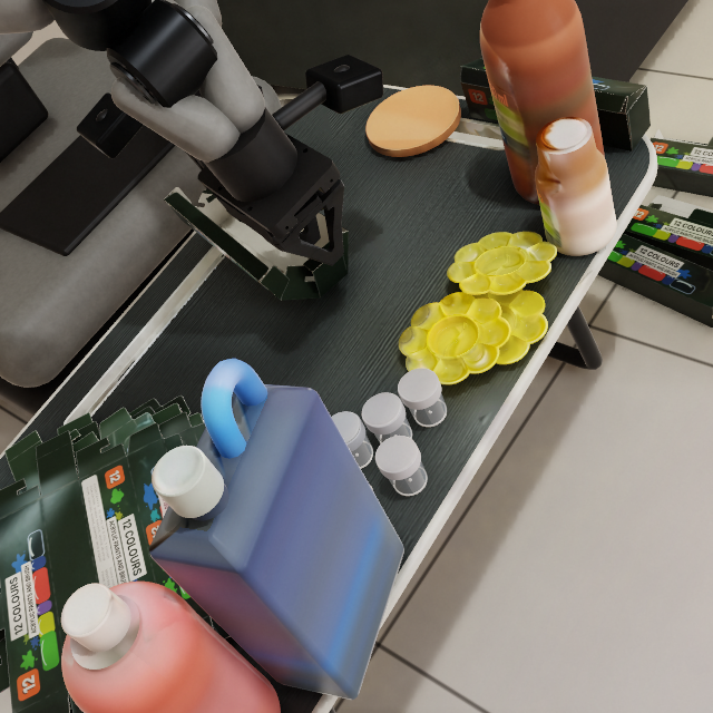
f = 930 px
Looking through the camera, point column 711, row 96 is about 1.140 metres away.
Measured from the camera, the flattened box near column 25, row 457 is 0.751 metres away.
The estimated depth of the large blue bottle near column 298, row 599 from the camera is 0.475 metres.
